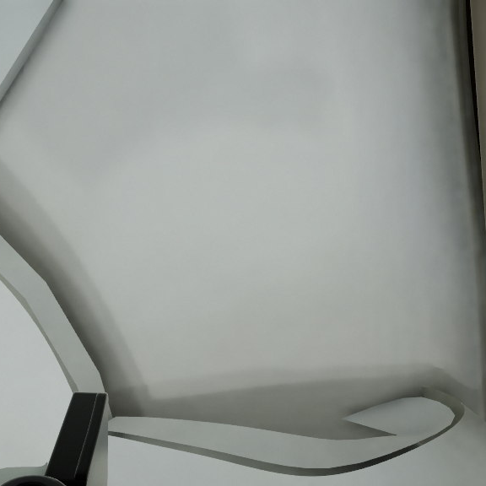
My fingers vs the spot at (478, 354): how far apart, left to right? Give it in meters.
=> 0.18m right.
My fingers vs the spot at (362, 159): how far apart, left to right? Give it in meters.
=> 0.08m right.
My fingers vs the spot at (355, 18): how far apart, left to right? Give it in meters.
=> 0.07m right.
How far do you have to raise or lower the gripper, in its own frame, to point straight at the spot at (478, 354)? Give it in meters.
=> 0.12m down.
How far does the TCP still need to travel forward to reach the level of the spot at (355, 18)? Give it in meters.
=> 0.30m.
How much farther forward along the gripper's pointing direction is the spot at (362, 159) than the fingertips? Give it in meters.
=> 0.30m.
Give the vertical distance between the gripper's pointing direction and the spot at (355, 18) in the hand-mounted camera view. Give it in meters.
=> 0.10m up.
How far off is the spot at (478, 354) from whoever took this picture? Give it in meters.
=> 0.53m.
